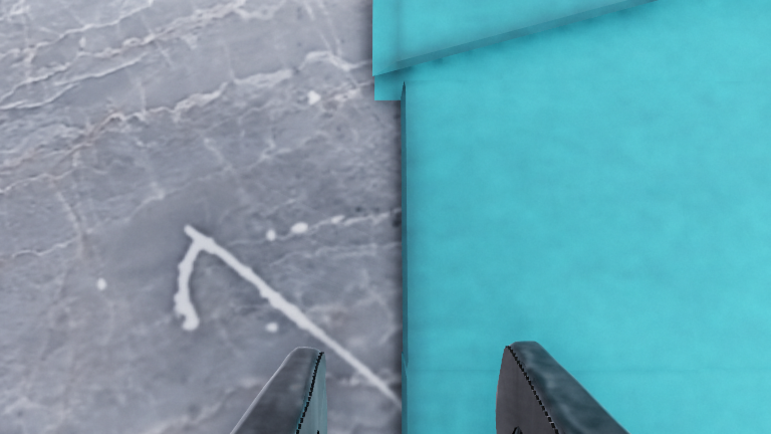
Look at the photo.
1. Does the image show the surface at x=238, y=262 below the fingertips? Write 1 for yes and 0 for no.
0
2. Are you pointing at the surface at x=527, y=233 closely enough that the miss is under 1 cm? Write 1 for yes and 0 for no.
0
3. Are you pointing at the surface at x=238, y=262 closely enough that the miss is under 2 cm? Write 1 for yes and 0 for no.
0
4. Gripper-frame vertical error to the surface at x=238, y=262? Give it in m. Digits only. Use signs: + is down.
0.013
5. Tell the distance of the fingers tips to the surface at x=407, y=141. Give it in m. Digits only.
0.064
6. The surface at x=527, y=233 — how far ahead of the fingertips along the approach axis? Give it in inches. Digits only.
1.9
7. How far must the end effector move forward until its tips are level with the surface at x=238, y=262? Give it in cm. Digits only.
4.8
